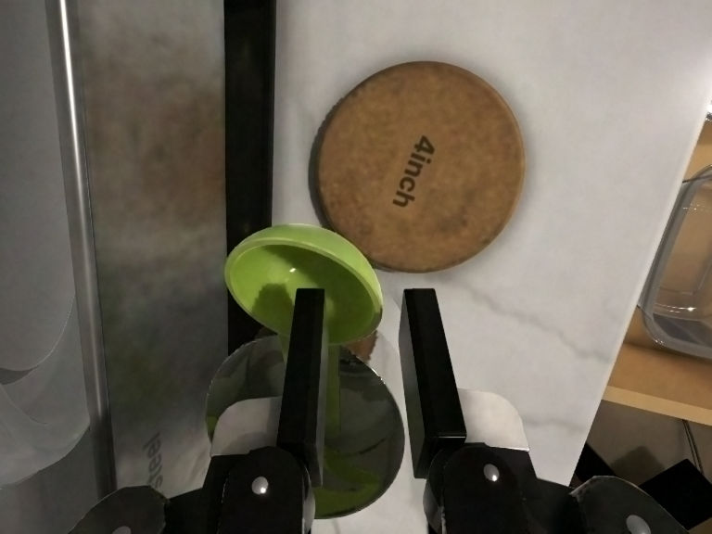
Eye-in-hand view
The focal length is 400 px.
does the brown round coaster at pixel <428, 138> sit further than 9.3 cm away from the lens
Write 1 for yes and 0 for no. 1
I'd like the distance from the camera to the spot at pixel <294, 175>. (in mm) 215 mm.
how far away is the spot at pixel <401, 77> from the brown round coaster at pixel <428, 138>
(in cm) 3.0 cm.
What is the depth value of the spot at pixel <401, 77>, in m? 0.185 m.
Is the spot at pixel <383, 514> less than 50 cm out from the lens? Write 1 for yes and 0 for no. 1
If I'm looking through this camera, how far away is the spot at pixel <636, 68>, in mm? 177 mm.
